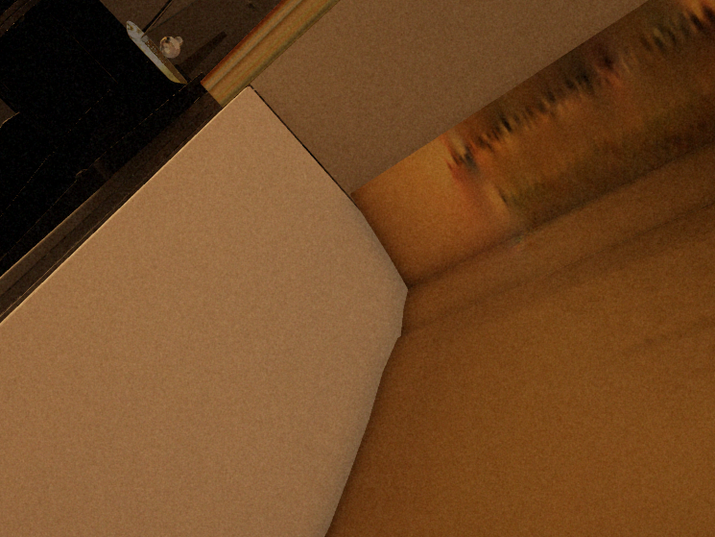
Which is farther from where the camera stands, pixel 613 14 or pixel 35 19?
pixel 35 19

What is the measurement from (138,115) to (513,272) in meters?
0.29

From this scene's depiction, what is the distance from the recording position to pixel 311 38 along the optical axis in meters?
0.20

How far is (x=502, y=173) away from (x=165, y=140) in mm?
282

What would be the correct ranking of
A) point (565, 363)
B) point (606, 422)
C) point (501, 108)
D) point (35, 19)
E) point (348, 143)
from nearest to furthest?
point (606, 422) → point (565, 363) → point (501, 108) → point (348, 143) → point (35, 19)

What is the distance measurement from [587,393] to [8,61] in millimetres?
384

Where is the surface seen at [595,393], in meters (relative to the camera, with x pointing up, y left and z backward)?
(-0.026, -0.050, -0.143)

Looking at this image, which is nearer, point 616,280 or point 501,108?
point 616,280

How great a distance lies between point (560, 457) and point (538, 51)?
111 millimetres

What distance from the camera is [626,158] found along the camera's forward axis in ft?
0.62

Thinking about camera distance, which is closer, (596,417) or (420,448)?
(596,417)

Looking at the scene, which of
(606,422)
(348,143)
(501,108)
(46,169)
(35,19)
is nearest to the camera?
(606,422)

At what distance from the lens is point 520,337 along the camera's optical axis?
6.89 inches

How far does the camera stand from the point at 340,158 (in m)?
0.23

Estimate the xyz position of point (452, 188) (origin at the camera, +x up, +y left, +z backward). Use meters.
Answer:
(0.026, -0.030, -0.217)

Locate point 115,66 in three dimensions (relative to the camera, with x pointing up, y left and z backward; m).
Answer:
(0.124, 0.148, -0.405)

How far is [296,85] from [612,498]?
0.501 ft

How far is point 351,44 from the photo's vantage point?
202 mm

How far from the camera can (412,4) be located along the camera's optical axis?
19.0 cm

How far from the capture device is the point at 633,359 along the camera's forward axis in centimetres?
14.3

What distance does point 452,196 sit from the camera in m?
0.22

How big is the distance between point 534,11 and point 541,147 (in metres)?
0.04

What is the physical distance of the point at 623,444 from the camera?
128 mm
